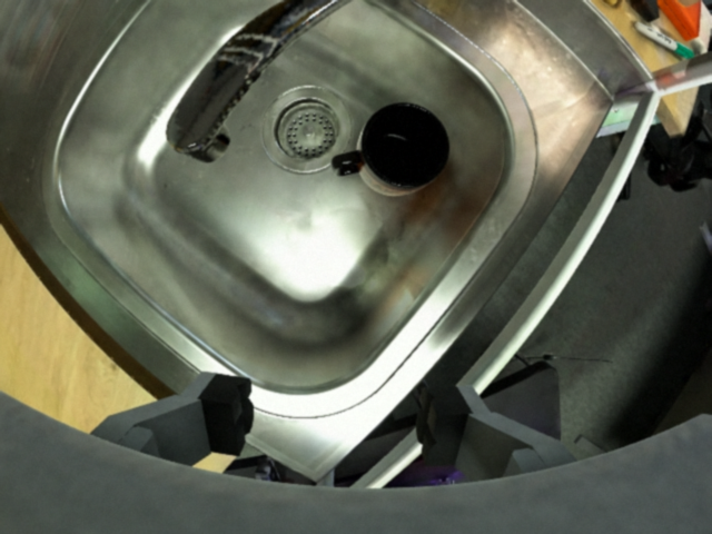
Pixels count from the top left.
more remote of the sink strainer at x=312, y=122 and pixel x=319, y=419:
The sink strainer at x=312, y=122.
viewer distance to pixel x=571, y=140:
9.9 inches.
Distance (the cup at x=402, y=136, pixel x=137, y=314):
14.3 inches.
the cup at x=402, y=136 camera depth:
15.3 inches.
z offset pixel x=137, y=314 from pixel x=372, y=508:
9.1 inches.
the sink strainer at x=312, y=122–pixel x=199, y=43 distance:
7.9 inches.
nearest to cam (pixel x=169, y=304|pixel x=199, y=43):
Pixel x=169, y=304.
